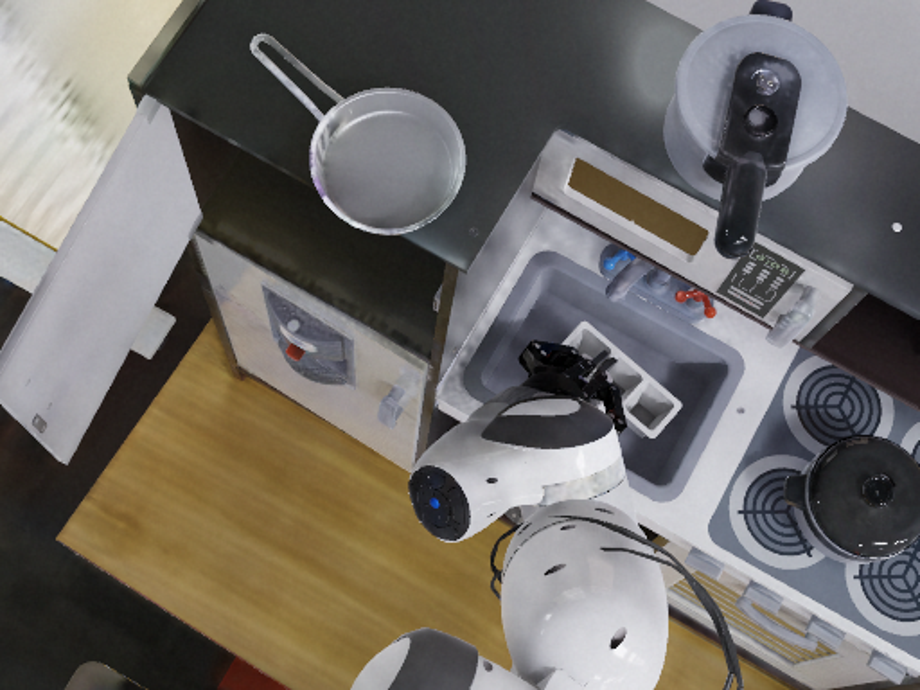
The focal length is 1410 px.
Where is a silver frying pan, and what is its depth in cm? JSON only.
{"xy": [383, 146], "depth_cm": 112.7}
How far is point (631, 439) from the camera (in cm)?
152.6
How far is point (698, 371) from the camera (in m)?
1.540
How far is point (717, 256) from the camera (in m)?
1.207
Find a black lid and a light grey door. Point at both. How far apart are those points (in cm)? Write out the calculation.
Black lid: at (865, 477), depth: about 137.6 cm
Light grey door: at (63, 380), depth: about 121.4 cm
Offset across the image: about 74.2 cm
Depth offset = 137.6 - 121.4 = 16.2 cm
Distance = sqrt(offset across the image^2 + depth offset^2) = sqrt(74.2^2 + 16.2^2) = 75.9 cm
